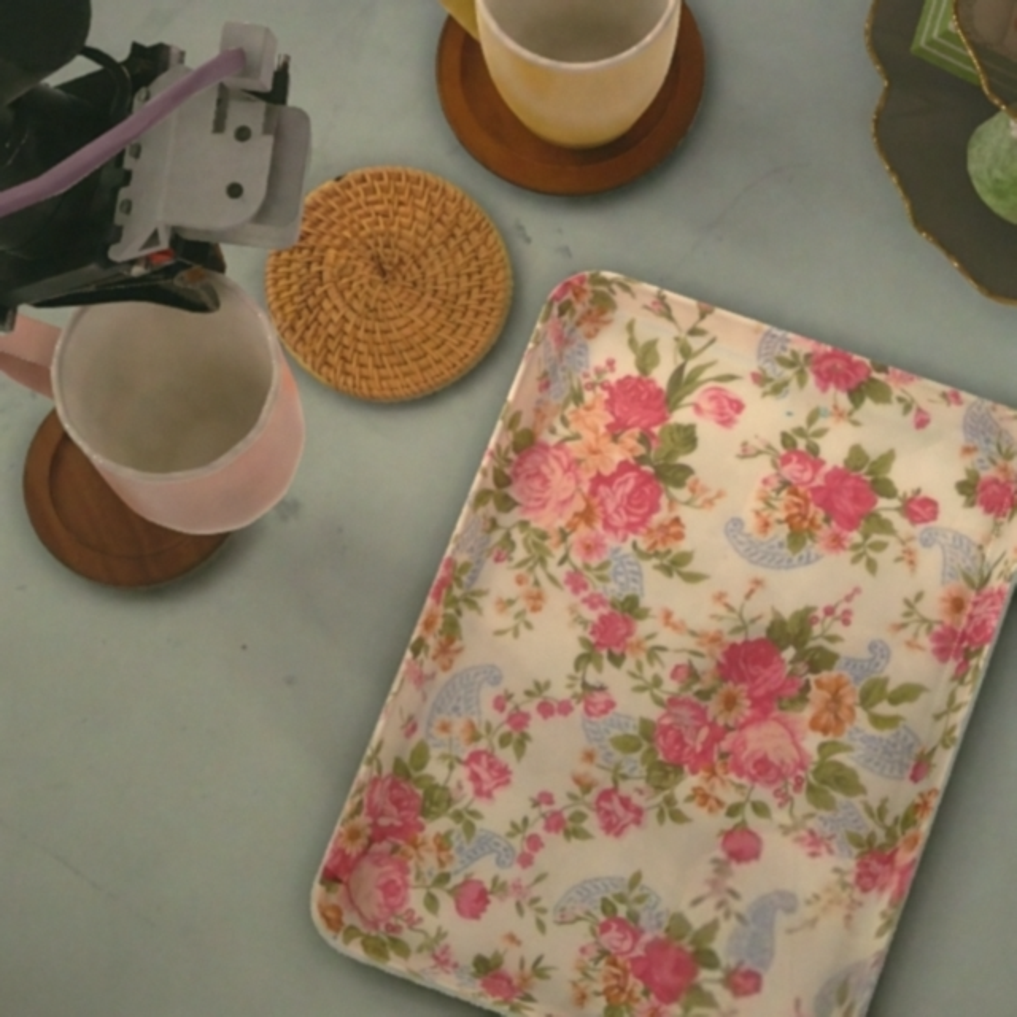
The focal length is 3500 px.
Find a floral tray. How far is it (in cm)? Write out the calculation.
Position in the image: (595, 800)
Edges: (427, 596), (948, 778)
Size in pixels = sqrt((948 - 427)^2 + (778 - 596)^2) = 552 px
Real size ≈ 21.7 cm
Depth = focal length * real size / size in pixels = 3500 * 21.7 / 552 = 137.6 cm
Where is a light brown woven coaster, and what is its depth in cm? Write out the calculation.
Position in the image: (364, 262)
Edges: (322, 384), (457, 186)
Size in pixels = sqrt((457 - 322)^2 + (384 - 186)^2) = 240 px
Real size ≈ 10.1 cm
Depth = focal length * real size / size in pixels = 3500 * 10.1 / 240 = 147.3 cm
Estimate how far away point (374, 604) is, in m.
1.40
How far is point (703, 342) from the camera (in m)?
1.43
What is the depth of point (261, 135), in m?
1.12
